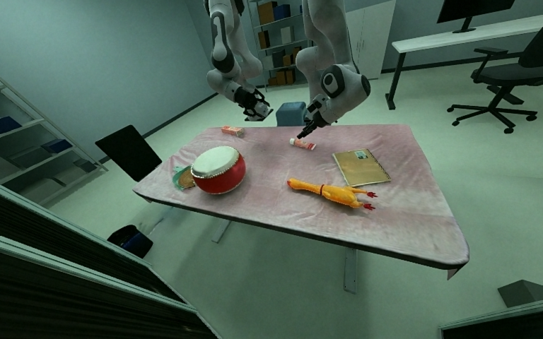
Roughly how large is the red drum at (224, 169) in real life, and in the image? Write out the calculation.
Physical size ≈ 22.5 cm
Opposite edges: (192, 177), (245, 164)
Size in the image = sqrt((245 - 192)^2 + (177 - 164)^2) = 55 px
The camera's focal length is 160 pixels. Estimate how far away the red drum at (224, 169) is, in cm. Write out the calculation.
Depth = focal length * physical size / size in the image = 160 * 22.5 / 55 = 65.5 cm
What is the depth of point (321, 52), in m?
0.789
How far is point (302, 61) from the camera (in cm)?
85.8
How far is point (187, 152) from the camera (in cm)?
107.4
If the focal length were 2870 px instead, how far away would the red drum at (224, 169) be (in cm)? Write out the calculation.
Depth = focal length * physical size / size in the image = 2870 * 22.5 / 55 = 1174.1 cm
